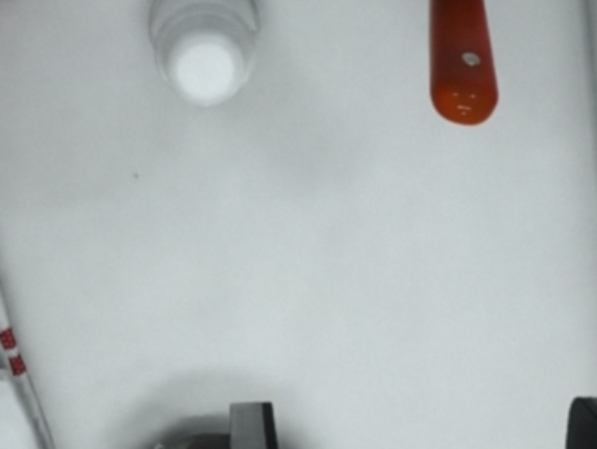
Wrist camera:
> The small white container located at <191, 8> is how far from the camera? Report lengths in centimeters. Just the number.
38
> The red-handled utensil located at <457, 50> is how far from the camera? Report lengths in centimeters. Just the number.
29
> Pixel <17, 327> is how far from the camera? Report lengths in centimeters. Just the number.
48
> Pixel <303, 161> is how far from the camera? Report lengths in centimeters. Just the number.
46
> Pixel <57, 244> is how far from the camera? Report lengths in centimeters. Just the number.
46
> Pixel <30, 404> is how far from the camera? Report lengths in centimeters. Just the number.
49
